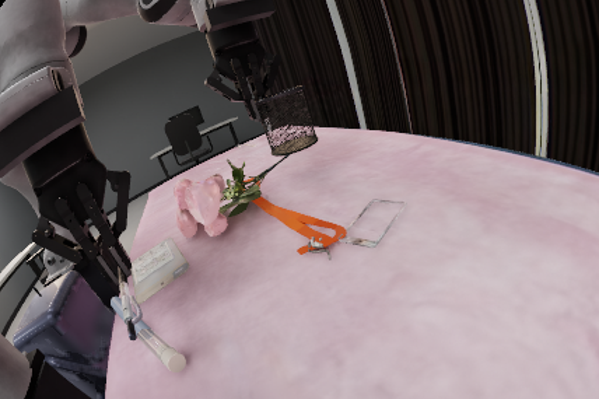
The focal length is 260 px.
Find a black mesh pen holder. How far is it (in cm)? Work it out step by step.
Location: (314, 140)
Edge pixels: (264, 129), (309, 114)
Size in pixels = √((309 − 264)² + (129 − 114)²) = 47 px
Actual size ≈ 7.5 cm
Depth = focal length × actual size / size in pixels = 260 × 7.5 / 47 = 41.5 cm
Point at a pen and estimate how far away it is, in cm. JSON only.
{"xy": [125, 286], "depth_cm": 19.2}
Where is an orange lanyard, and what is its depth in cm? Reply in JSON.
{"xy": [323, 240], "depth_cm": 30.2}
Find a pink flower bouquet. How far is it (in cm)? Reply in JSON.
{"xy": [196, 205], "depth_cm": 35.6}
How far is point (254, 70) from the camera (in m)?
0.342
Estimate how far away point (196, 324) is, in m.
0.243
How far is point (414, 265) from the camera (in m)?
0.235
